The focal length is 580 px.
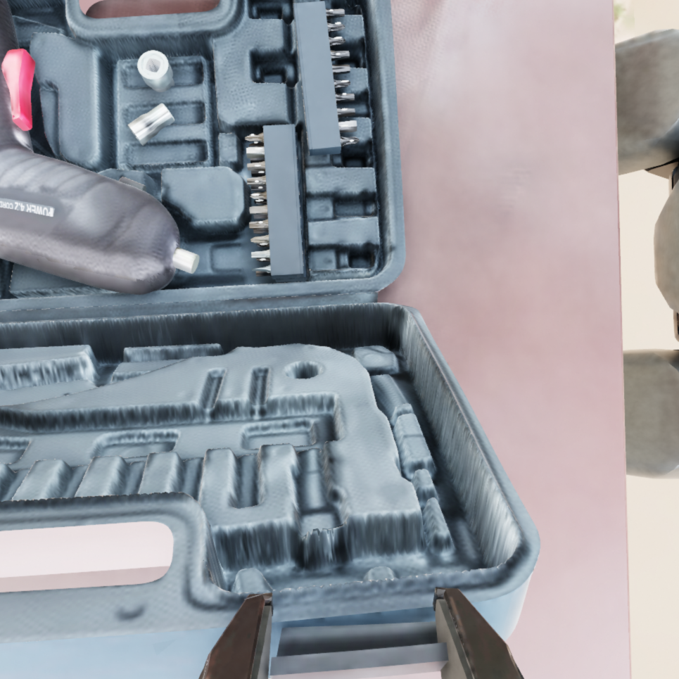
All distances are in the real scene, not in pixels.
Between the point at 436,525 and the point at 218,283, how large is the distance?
0.649 ft

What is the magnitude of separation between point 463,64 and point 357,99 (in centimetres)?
7.1

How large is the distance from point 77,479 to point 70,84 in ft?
0.741

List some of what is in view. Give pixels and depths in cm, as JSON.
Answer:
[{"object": "grey bit holder strip", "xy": [278, 165], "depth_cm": 30.5}, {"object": "small socket", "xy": [141, 124], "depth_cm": 31.1}]

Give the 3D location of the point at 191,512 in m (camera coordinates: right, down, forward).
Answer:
(-0.039, 0.046, 0.152)

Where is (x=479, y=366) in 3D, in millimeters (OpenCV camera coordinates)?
(78, 15, 321)

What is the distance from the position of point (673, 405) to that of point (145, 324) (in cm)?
34.1

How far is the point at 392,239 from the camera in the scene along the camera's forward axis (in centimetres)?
30.1

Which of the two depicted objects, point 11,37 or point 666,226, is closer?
point 11,37

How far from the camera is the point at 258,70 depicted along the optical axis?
32.0 cm

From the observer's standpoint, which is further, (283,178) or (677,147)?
(677,147)

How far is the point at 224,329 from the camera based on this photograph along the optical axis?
0.287m

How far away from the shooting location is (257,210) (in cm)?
30.5

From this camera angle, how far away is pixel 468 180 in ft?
1.085

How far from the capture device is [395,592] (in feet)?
0.411

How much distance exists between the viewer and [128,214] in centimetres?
27.9

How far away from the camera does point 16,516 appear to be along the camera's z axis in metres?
0.153

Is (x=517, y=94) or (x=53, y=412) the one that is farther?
(x=517, y=94)
